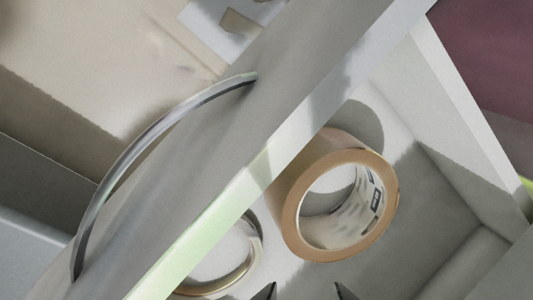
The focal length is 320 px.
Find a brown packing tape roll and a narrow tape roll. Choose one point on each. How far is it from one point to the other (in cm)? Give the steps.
Brown packing tape roll: pixel (371, 215), depth: about 27.3 cm
Narrow tape roll: pixel (255, 260), depth: about 28.0 cm
Difference across the image: about 10.9 cm
Depth difference = 28.0 - 27.3 = 0.7 cm
Straight-line distance = sqrt(difference across the image^2 + depth difference^2) = sqrt(10.9^2 + 0.7^2) = 10.9 cm
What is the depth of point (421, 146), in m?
0.323
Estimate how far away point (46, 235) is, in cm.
50.7
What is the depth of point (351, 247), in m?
0.266
